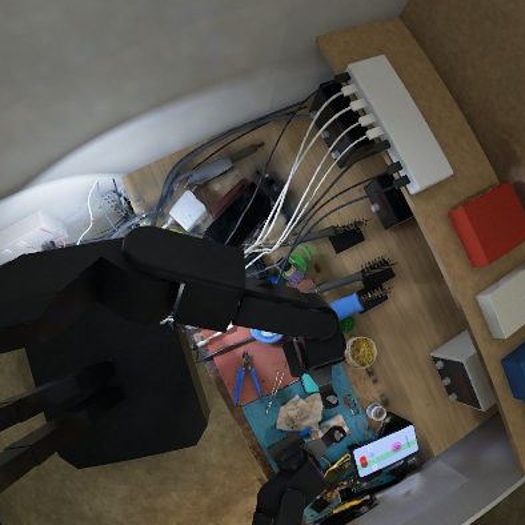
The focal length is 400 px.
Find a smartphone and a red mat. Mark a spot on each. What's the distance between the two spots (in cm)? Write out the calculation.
Smartphone: pixel (389, 444), depth ≈ 79.2 cm
Red mat: pixel (232, 360), depth ≈ 81.0 cm
Gap in the image plane ≈ 38.9 cm
Depth gap = 81.0 - 79.2 = 1.8 cm
Distance = sqrt(gap in the image plane^2 + depth gap^2) = sqrt(38.9^2 + 1.8^2) = 38.9 cm
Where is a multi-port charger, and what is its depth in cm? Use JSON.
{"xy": [373, 96], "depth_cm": 61.3}
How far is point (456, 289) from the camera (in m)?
0.621
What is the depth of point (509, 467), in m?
0.643
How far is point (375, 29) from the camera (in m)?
0.678
